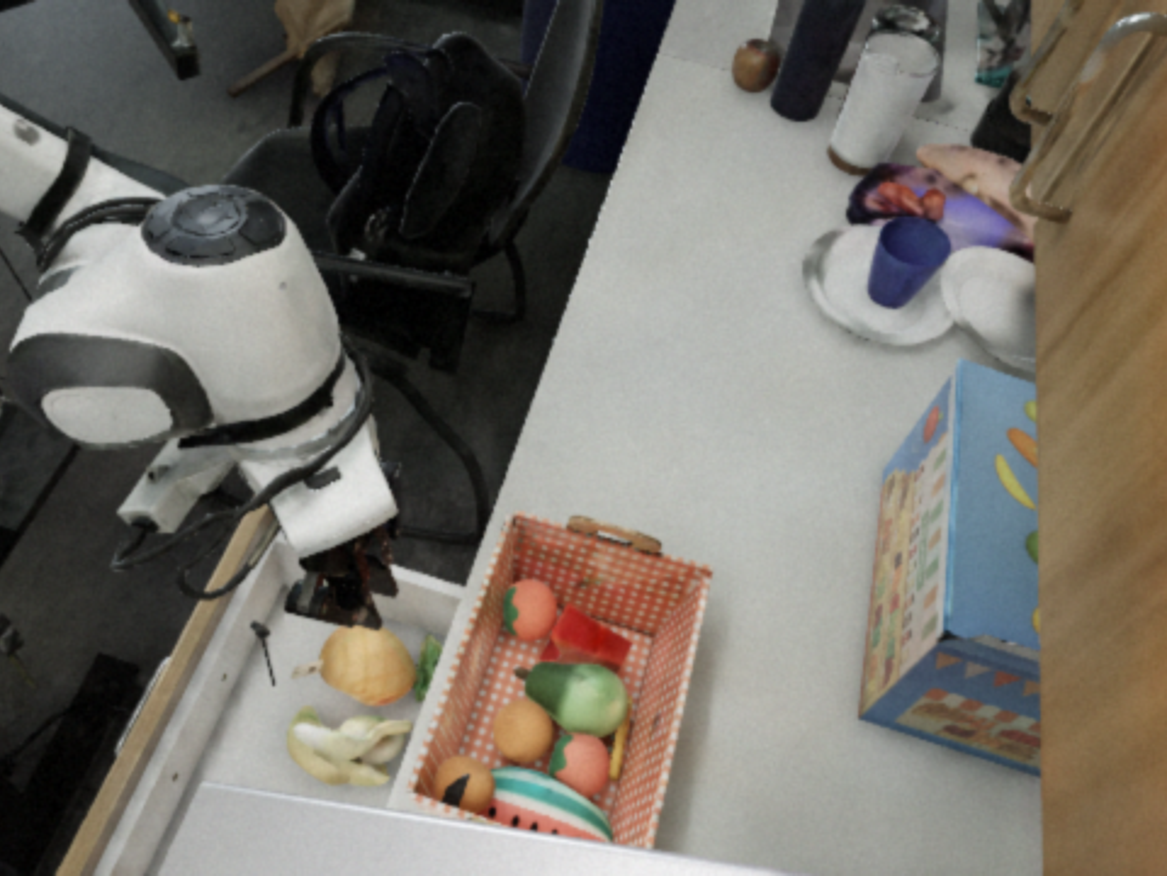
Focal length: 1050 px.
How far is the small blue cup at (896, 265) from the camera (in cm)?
112.7
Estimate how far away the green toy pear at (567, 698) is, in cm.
85.4
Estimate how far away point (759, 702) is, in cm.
92.6
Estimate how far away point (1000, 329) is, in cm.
119.6
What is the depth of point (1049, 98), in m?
0.60
